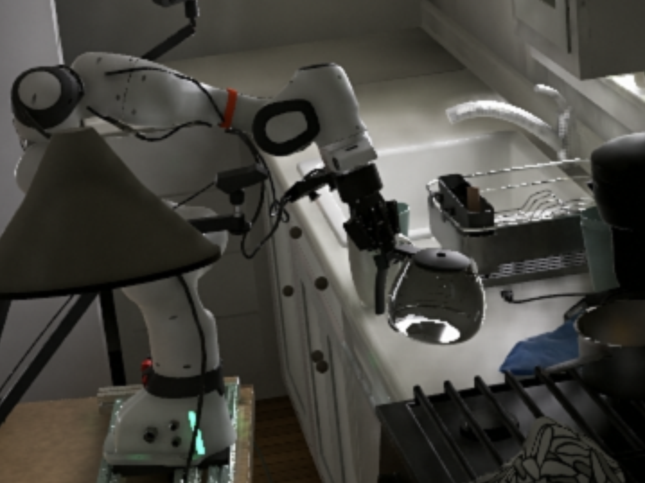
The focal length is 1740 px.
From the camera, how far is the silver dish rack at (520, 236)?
Around 318 centimetres.
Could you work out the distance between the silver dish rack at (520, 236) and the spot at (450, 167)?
I'd say 95 centimetres.
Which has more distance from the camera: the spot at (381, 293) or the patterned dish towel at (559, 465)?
I think the spot at (381, 293).
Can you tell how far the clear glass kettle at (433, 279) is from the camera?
The clear glass kettle at (433, 279) sits about 279 centimetres away.
